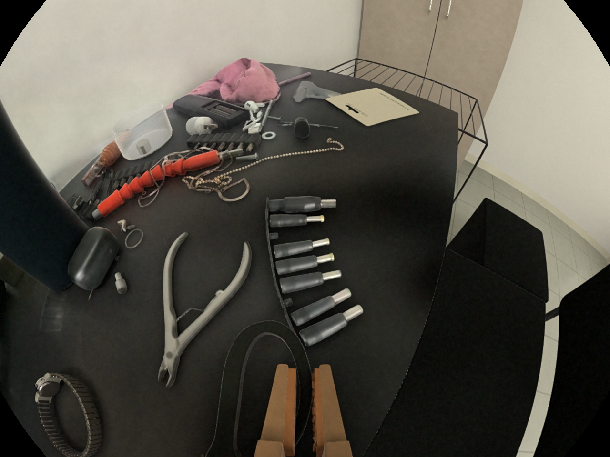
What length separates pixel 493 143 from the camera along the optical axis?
1302 millimetres

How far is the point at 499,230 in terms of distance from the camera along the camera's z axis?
620mm

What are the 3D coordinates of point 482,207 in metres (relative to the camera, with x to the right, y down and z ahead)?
(0.656, -0.079, 0.710)

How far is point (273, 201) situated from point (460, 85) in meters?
1.167

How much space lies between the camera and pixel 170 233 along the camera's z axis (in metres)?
0.180

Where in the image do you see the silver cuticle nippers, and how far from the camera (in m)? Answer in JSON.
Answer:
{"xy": [177, 345], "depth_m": 0.123}

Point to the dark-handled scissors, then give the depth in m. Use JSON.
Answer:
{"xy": [229, 388], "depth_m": 0.077}

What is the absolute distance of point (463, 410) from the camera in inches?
13.07

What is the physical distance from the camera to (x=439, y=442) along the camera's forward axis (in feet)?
0.972

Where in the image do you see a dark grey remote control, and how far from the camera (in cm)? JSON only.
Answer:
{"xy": [223, 111], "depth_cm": 28.6}

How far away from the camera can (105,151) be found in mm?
225

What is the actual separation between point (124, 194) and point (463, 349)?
67.8 cm

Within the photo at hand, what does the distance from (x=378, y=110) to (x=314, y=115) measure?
0.097 meters

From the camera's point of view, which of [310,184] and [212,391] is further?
[310,184]

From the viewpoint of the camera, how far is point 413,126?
28.8 centimetres

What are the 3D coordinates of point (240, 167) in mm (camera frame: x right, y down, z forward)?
(-64, -62, 228)

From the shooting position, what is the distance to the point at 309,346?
0.435 ft

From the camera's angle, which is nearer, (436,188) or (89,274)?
(89,274)

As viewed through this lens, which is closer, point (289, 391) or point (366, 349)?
point (289, 391)

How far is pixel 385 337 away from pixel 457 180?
1644 millimetres

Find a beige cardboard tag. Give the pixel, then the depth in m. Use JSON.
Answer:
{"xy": [371, 110], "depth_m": 0.304}

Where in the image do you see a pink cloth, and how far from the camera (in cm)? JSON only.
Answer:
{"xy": [236, 77], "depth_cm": 31.7}
